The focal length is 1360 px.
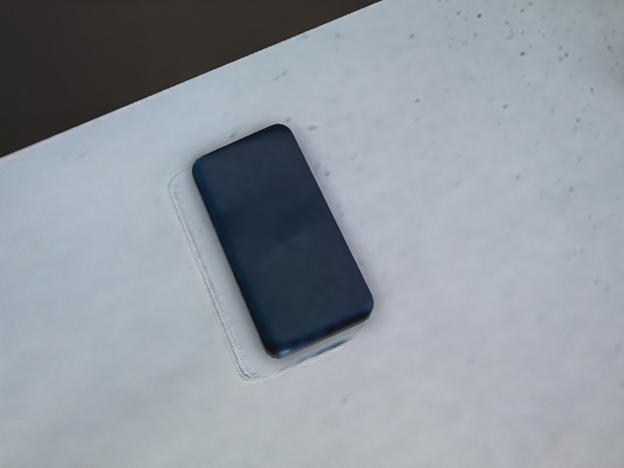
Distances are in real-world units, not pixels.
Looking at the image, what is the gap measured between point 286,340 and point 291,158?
0.148 metres

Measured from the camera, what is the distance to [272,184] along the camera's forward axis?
1.025 metres

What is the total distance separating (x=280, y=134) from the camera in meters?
1.045

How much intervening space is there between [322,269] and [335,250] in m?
0.018

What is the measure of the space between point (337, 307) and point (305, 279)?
1.25 inches

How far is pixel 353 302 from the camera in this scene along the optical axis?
985 mm

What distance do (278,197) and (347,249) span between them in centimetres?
6.7

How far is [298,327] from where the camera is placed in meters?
0.975

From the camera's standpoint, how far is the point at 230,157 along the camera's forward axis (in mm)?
1034

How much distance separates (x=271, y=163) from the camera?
40.67 inches

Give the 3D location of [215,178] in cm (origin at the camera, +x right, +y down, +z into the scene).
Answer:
(-7.2, -4.2, 102.6)

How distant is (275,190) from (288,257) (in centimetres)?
5.7

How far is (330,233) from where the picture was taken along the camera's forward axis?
1009 millimetres

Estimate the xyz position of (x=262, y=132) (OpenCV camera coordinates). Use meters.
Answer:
(-0.038, -0.078, 1.045)

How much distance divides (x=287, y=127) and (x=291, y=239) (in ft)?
0.312

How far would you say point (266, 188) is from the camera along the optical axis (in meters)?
1.023

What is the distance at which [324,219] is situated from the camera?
1.014 m

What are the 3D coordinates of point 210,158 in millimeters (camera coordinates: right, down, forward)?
(-77, -57, 1033)
